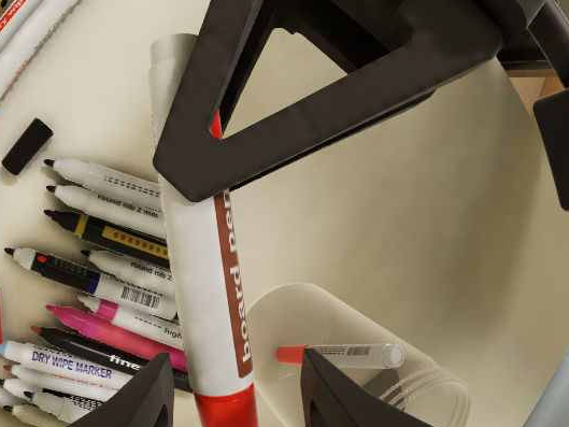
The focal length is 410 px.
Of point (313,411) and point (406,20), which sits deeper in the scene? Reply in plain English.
Point (313,411), I'd say.
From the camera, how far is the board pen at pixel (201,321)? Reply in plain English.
The board pen at pixel (201,321) sits about 9.5 cm away.
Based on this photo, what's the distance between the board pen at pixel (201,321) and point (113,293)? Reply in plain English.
19.4 cm
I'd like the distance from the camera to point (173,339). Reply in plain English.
It's roughly 28.9 cm from the lens.
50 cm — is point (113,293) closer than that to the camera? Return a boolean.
true
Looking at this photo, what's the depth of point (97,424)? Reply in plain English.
The camera is 6.0 cm from point (97,424).
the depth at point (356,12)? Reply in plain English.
Close to 8.8 cm.
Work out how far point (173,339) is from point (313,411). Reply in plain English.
approx 21.5 cm
